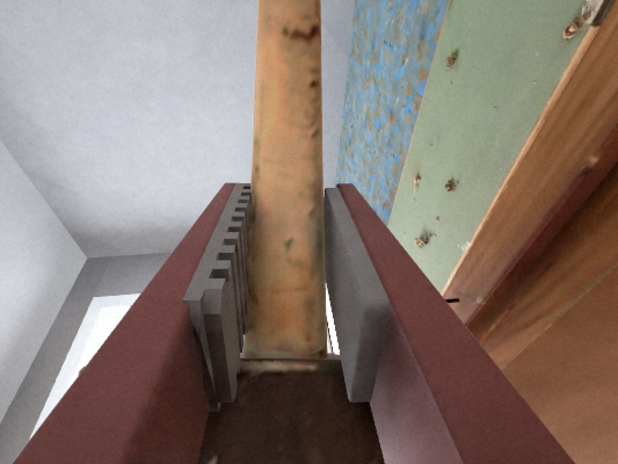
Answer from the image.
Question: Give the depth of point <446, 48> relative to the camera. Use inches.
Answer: About 29.9 inches from the camera.

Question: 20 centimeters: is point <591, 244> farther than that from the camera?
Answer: no

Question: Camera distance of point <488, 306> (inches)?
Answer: The depth is 3.7 inches.

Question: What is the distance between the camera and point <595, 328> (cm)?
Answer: It's roughly 8.4 centimeters from the lens.

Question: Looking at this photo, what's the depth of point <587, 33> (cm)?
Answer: Close to 44.3 centimeters.

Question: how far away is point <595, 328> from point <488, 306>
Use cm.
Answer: Estimated: 2.4 centimeters.

